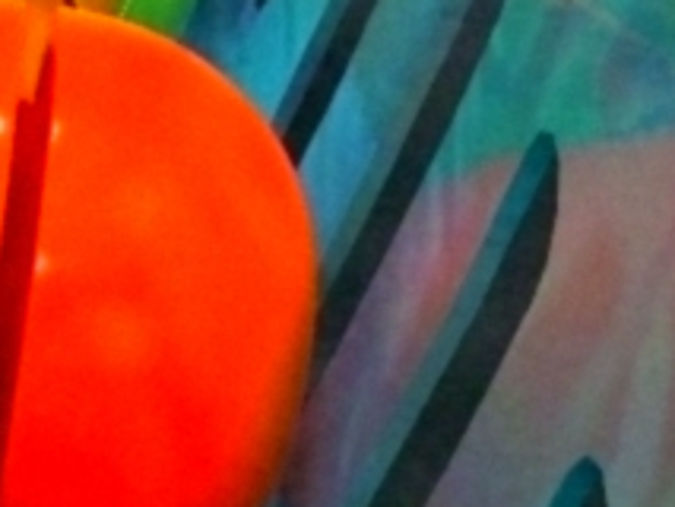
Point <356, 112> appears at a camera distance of 232 mm.
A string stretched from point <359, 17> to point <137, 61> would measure 93 mm.
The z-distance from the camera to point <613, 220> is 151 mm.
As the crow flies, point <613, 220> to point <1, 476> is 66 mm.
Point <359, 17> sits 298 mm from the camera.
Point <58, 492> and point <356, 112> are 54 mm apart.
